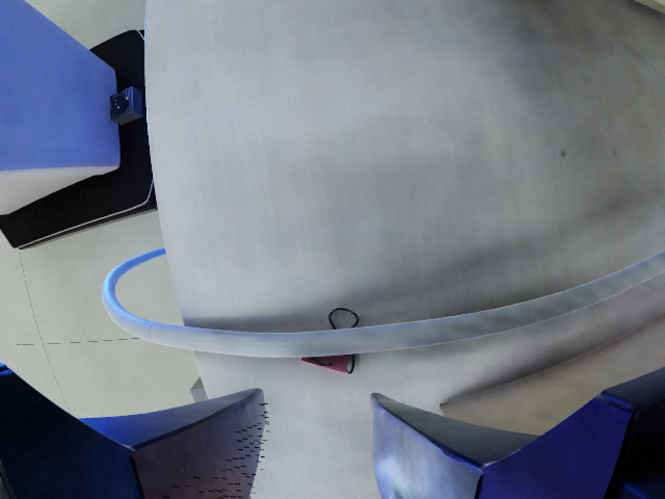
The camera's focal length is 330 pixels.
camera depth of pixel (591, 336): 11 centimeters
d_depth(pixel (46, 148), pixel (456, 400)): 31 centimeters
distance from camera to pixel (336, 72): 10 centimeters
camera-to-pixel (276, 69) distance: 10 centimeters
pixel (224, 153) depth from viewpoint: 10 centimeters
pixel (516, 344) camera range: 11 centimeters
